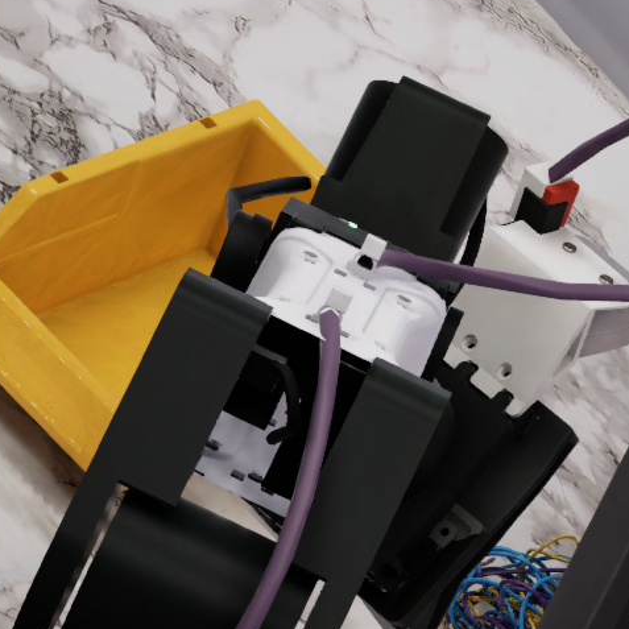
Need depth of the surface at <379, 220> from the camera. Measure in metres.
It's roughly 1.89 meters from the lens.

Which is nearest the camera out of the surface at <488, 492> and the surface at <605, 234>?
It looks like the surface at <488, 492> is nearer.

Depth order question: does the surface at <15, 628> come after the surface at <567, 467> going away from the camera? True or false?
False.

